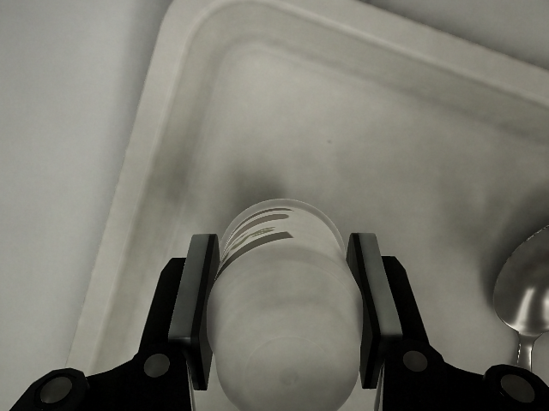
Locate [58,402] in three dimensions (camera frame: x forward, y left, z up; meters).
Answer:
(0.085, 0.041, -0.037)

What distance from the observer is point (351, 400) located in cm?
20.6

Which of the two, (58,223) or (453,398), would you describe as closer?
(453,398)

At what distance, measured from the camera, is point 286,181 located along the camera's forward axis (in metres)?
0.185

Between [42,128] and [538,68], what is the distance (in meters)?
0.191

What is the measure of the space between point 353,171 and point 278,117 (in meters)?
0.038

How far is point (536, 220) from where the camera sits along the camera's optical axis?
0.188 m

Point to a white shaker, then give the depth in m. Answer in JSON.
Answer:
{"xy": [256, 338], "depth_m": 0.086}

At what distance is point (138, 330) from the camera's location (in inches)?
7.82

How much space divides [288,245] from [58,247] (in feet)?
0.440

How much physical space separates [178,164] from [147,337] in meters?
0.091

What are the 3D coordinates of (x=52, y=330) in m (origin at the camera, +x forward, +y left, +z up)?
(0.206, 0.102, -0.057)

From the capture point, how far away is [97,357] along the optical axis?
0.594 feet

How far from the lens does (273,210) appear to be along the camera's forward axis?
0.145 m

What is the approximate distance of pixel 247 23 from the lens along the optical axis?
0.539ft

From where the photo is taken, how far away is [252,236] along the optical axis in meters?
0.121

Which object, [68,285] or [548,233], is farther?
[68,285]

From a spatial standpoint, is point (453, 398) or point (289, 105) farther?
point (289, 105)
